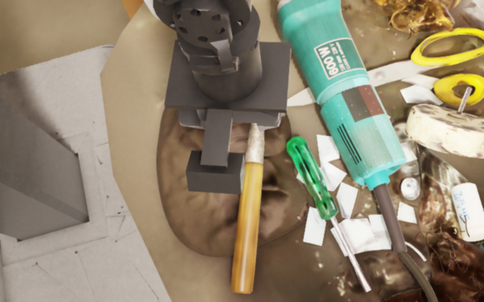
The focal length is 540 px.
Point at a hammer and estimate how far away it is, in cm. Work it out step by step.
Location: (242, 267)
Endpoints: (238, 207), (259, 209)
Size in the image = √((259 - 238)² + (209 - 207)²) = 21 px
Actual size ≈ 2.3 cm
Depth = focal length × actual size / size in the image = 540 × 2.3 / 21 = 59.1 cm
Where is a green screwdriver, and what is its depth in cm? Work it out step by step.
Location: (307, 165)
Endpoints: (292, 137), (369, 290)
Size in the image = √((369 - 292)² + (290 - 137)²) = 171 px
Actual size ≈ 18.8 cm
Depth = focal length × actual size / size in the image = 540 × 18.8 / 171 = 59.4 cm
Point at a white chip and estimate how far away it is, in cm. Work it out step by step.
Location: (344, 200)
Endpoints: (341, 213), (349, 185)
Size in the image = √((349 - 341)² + (213 - 185)²) = 29 px
Actual size ≈ 3.4 cm
Depth = focal length × actual size / size in the image = 540 × 3.4 / 29 = 63.3 cm
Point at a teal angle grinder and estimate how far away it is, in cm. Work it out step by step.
Location: (324, 38)
Endpoints: (295, 58), (351, 37)
Size in the image = √((351 - 295)² + (58 - 37)²) = 60 px
Actual size ≈ 6.8 cm
Depth = focal length × actual size / size in the image = 540 × 6.8 / 60 = 61.2 cm
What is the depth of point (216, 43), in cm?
35.3
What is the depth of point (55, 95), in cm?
95.3
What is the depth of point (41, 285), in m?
0.852
